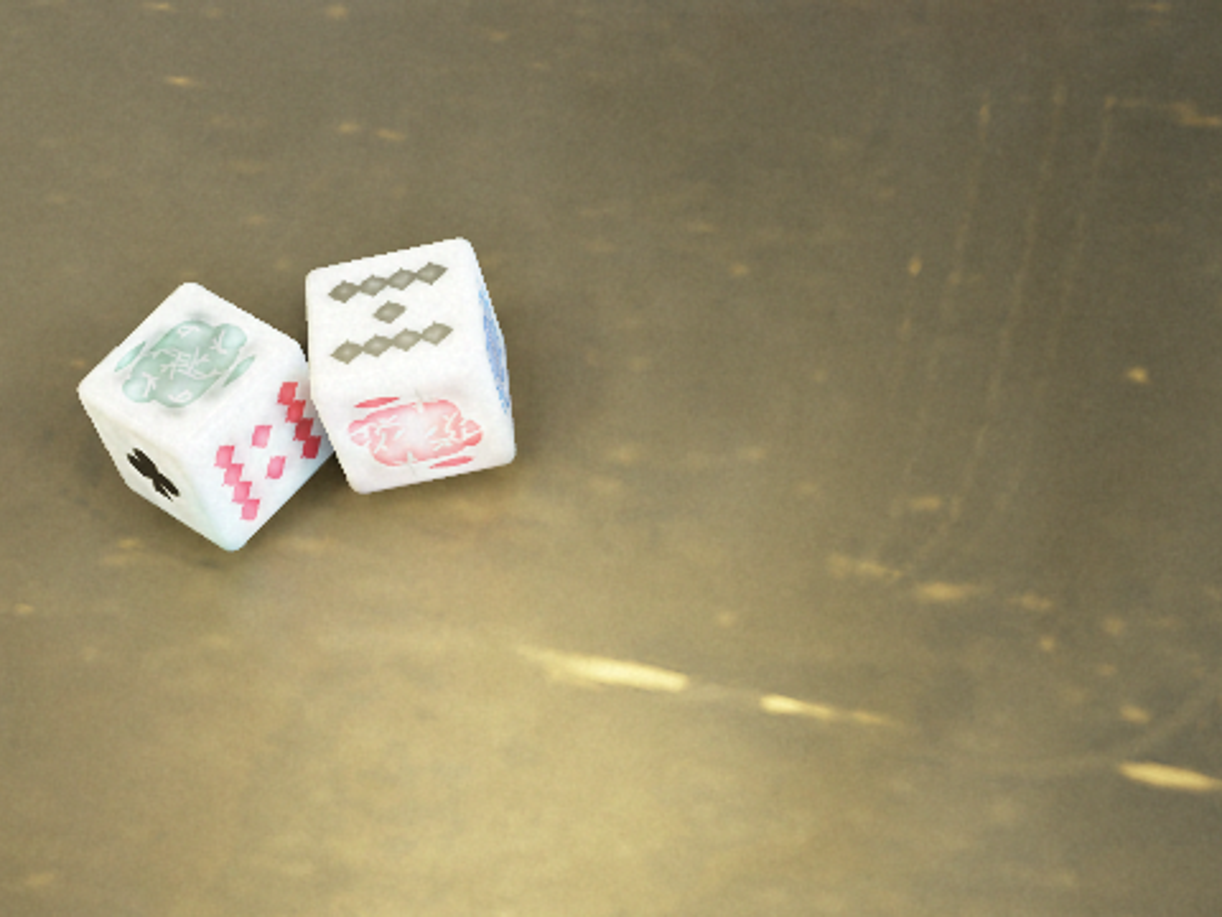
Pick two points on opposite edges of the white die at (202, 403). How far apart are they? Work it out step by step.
Physical size ≈ 2.1 cm
Edge pixels: (132, 333), (292, 493)
Apparent size = √((292 - 132)² + (493 - 333)²) = 226 px
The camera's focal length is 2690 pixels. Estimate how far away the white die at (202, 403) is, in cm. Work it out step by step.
Depth = focal length × physical size / apparent size = 2690 × 2.1 / 226 = 25.0 cm
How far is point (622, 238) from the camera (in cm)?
26.8
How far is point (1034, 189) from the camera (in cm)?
26.1
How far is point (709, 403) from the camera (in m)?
0.253
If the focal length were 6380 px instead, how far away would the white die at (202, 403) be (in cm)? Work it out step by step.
Depth = focal length × physical size / apparent size = 6380 × 2.1 / 226 = 59.3 cm
